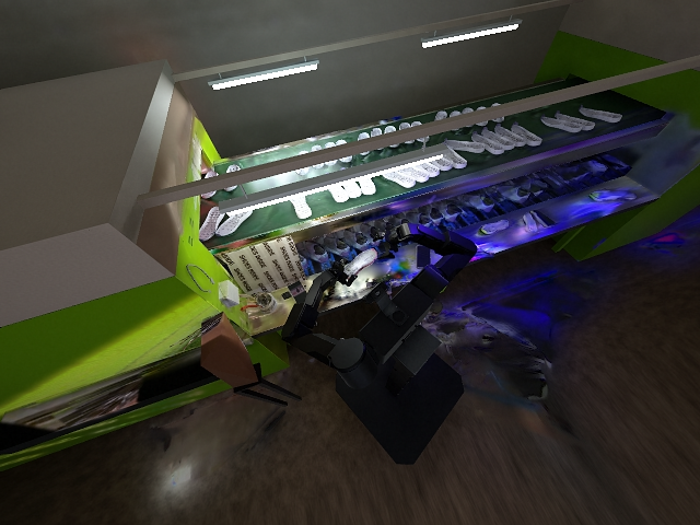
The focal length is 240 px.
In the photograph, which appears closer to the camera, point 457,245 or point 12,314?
point 12,314

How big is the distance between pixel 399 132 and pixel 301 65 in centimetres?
104.5

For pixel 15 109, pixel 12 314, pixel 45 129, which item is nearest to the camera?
pixel 12 314

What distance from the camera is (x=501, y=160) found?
134.0cm

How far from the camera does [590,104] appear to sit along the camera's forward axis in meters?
1.614

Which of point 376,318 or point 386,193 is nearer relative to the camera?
point 376,318

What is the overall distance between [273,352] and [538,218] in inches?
72.91

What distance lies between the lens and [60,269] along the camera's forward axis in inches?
23.96

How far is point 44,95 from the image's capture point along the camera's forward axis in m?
1.071

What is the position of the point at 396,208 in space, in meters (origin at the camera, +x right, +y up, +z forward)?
(0.237, 0.276, 1.234)

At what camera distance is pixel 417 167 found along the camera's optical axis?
1315mm

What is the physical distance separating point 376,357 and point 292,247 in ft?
2.171

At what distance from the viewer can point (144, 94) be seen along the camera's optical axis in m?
0.996

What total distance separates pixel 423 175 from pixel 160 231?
1.175m

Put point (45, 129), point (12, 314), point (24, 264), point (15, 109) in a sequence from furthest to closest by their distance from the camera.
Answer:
point (15, 109)
point (45, 129)
point (12, 314)
point (24, 264)

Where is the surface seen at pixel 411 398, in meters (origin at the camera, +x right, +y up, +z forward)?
(0.365, -0.804, 1.429)

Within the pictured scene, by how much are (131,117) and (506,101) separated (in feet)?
7.124

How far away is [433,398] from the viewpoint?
142.1 cm

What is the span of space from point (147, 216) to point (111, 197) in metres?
0.097

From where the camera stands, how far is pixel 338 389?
4.861 ft

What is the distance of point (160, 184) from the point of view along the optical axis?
0.826 metres

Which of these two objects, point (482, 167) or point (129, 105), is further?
point (482, 167)

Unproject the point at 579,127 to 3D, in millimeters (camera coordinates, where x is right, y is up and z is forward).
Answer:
(1364, 804, 1441)
